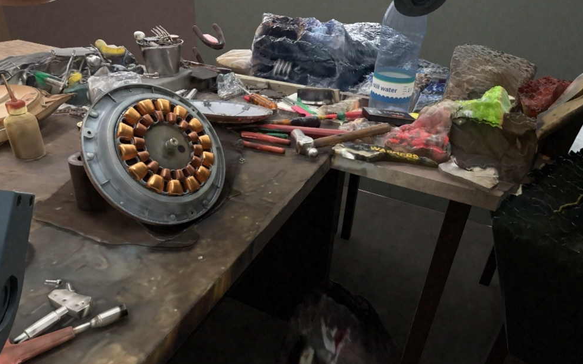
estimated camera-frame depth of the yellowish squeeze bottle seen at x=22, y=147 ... 63.5 centimeters.
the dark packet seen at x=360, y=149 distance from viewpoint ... 71.8 centimeters.
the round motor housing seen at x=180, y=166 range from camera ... 54.1 centimeters.
